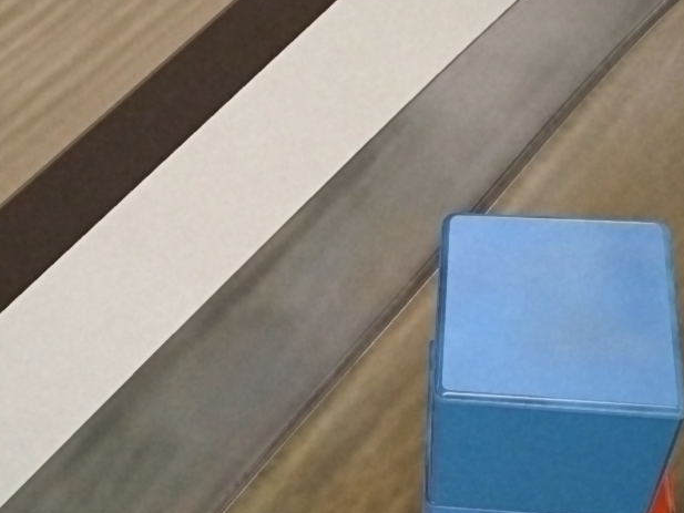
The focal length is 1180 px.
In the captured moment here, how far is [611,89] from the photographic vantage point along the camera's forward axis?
31.1 centimetres

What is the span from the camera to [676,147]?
0.298 m

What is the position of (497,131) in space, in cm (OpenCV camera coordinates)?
(3.9, -3.1, 29.9)

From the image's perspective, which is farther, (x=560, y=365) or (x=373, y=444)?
(x=373, y=444)

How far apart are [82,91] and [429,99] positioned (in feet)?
0.594

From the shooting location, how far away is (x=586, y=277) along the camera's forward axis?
153mm

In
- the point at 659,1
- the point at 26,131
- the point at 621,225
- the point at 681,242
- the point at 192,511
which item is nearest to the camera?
the point at 26,131

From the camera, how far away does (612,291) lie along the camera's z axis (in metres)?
0.151

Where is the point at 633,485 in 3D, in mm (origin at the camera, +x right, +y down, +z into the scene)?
(37, 30, 156)

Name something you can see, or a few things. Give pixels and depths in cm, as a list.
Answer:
- blue cube [583, 402]: 14.2 cm

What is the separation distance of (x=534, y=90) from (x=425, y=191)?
0.144 ft

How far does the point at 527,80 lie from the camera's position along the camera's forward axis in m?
0.309

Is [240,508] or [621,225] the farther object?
[240,508]

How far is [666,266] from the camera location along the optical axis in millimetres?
153

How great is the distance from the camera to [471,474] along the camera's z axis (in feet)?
0.518

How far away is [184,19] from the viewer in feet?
0.465

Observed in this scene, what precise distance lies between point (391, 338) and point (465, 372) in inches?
4.85
